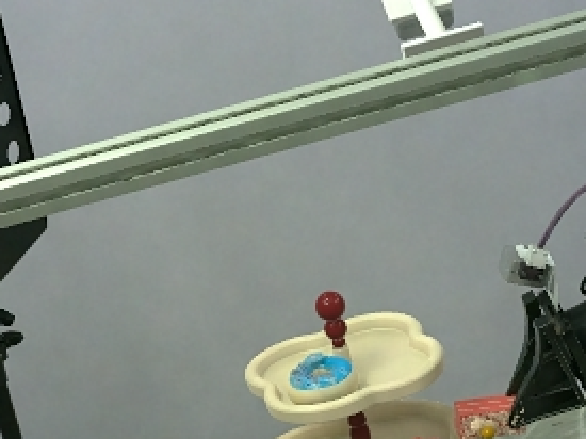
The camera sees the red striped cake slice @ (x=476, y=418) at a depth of 11 ft.
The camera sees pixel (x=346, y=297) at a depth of 12 ft.
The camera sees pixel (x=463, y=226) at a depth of 12 ft.
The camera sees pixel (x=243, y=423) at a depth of 12 ft.
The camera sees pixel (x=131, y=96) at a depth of 12 ft.
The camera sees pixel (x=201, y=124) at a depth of 8 ft.
